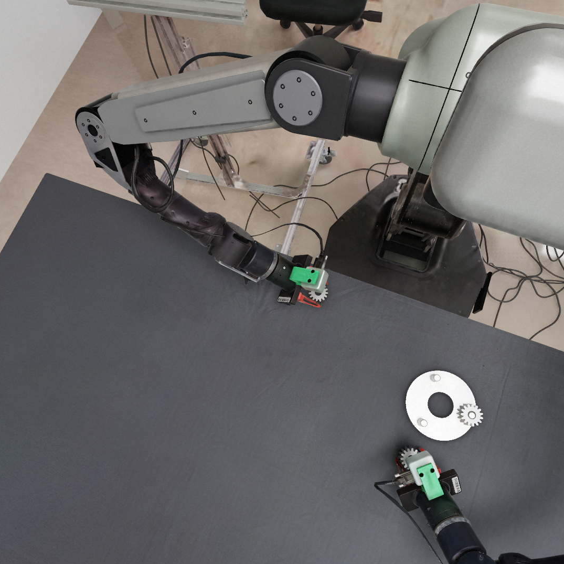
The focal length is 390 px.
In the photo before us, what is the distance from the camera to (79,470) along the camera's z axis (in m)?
0.824

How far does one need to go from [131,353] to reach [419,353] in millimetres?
643

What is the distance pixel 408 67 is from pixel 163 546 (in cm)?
91.8

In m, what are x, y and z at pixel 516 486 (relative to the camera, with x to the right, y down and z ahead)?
(0.452, 0.394, 0.729)

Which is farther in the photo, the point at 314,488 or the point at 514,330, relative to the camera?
the point at 514,330

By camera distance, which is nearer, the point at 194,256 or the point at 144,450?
the point at 144,450

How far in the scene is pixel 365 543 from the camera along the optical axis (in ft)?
2.387

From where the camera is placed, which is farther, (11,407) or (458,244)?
(458,244)

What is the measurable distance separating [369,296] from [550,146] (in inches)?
25.47

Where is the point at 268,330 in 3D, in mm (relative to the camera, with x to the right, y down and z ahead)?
(-31, 111, 866)

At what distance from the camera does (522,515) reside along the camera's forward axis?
2.342 feet

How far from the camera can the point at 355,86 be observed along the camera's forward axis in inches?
17.15

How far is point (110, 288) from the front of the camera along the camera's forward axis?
936 millimetres

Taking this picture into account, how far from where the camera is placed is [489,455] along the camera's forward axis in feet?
2.456

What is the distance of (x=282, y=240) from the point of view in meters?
1.893

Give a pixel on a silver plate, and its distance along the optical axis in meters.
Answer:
(415, 399), 0.784 meters

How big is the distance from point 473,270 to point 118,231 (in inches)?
47.69

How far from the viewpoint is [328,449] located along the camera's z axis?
0.783m
